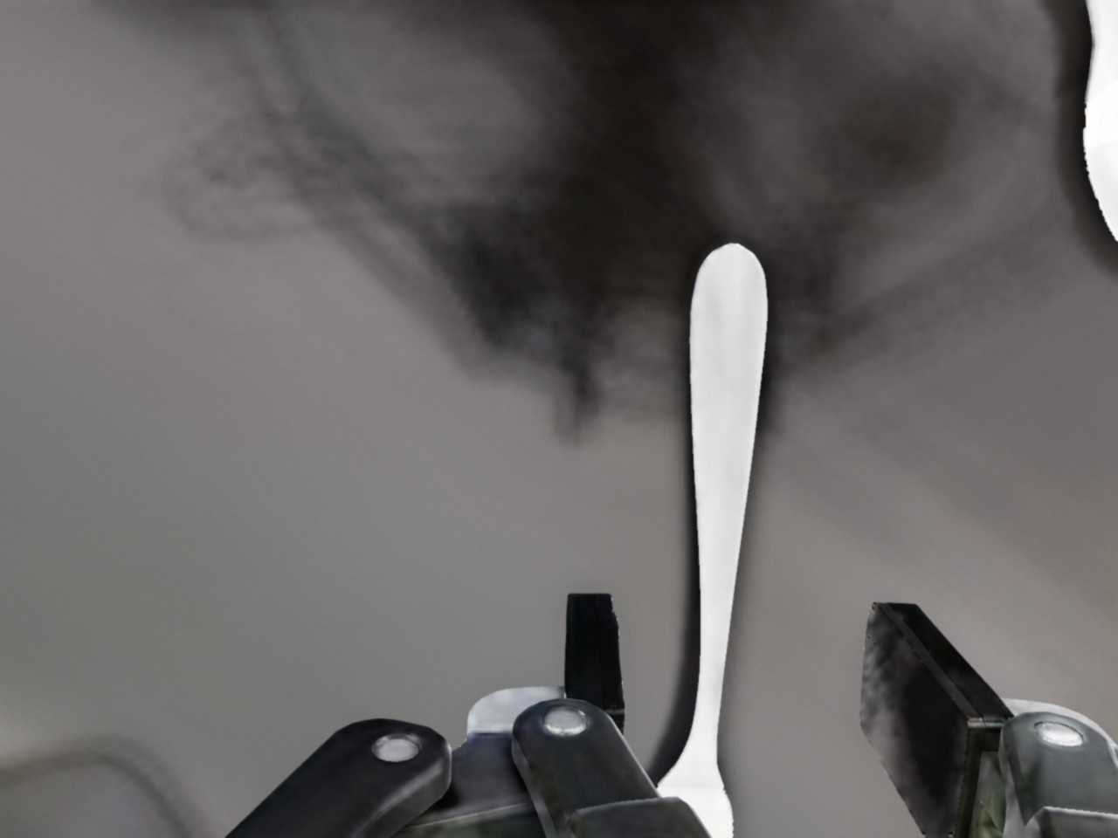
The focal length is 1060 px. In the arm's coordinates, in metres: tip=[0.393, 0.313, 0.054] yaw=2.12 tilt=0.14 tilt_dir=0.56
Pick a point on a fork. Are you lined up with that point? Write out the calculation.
Fork: pixel (721, 362)
Going straight down, the gripper lands at: (700, 528)
Error right in the image ≈ 0.002 m
Error up in the image ≈ 0.032 m
Image right, in the arm's axes = (cos(yaw), sin(yaw)) = (cos(2.12), sin(2.12)) = (-0.522, 0.853)
Image up, in the arm's axes = (-sin(yaw), cos(yaw)) = (-0.853, -0.522)
Move = error right · image right + error up · image up = 0.002 · (-0.522, 0.853) + 0.032 · (-0.853, -0.522) = (-0.028, -0.015) m
Target = tip + move = (0.393, 0.313) + (-0.028, -0.015) = (0.365, 0.298) m
Distance to move = √((-0.028)² + (-0.015)²) = 0.032 m
Lined up (within 0.02 m)? 0.032 ≥ 0.02, so no
